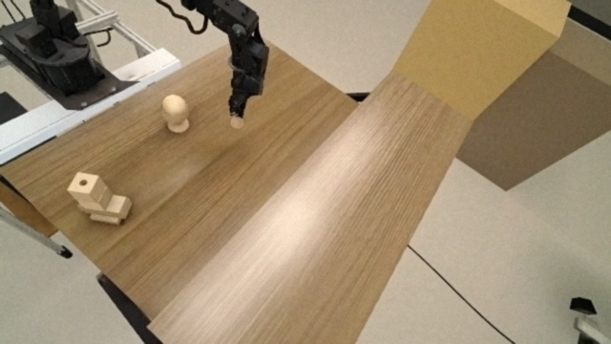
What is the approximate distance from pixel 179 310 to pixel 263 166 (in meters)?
0.33

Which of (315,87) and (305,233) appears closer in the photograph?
(305,233)

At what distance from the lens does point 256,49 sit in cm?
42.6

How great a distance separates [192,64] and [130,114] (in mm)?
195

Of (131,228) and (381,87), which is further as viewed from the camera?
(381,87)

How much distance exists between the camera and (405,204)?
478mm

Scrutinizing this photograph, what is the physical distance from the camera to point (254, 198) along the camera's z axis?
57.4cm

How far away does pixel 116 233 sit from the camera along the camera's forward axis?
49.0cm

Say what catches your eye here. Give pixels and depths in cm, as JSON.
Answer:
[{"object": "wooden cube", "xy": [100, 206], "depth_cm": 45.1}, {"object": "wooden block", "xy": [83, 182], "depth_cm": 42.9}, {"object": "wooden egg cup", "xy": [176, 122], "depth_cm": 57.9}]

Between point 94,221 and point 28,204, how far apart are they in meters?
0.75

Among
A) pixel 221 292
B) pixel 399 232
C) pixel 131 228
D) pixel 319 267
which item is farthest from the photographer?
pixel 131 228

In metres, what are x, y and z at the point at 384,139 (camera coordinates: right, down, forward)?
(0.143, -0.060, 0.542)

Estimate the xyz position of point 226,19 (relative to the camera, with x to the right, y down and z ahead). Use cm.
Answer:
(-10.2, -19.8, 38.8)

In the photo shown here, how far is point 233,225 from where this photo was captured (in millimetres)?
538

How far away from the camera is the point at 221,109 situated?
66.6cm

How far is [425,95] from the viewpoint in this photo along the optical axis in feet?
2.08

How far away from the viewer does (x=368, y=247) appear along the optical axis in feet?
1.40

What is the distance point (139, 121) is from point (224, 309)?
0.44 meters
